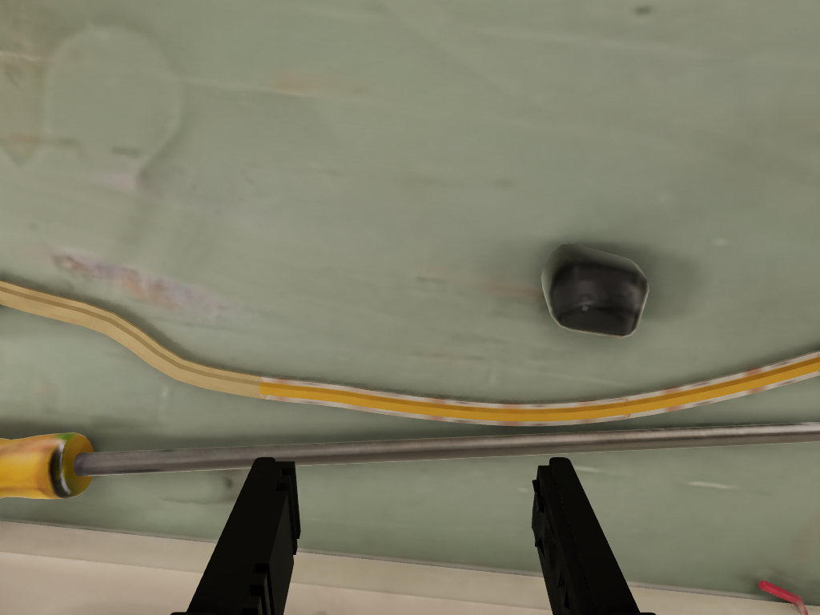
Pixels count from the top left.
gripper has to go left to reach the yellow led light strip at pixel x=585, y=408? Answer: no
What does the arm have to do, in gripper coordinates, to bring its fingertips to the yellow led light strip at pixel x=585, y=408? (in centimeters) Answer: 5.4 cm to the right, 3.1 cm down, 7.8 cm forward
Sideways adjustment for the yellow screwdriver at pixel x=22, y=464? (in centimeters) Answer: 12.3 cm to the left
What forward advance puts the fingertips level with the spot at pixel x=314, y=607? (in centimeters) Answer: approx. 7.4 cm
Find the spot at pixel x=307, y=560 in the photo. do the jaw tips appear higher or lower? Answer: higher
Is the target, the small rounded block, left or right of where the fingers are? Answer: right
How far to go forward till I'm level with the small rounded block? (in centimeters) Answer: approx. 6.7 cm
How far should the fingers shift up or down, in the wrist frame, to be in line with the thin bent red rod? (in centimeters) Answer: 10.2 cm down
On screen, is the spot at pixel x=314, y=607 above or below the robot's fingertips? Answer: below
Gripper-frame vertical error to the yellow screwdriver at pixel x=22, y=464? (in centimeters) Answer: 5.0 cm down
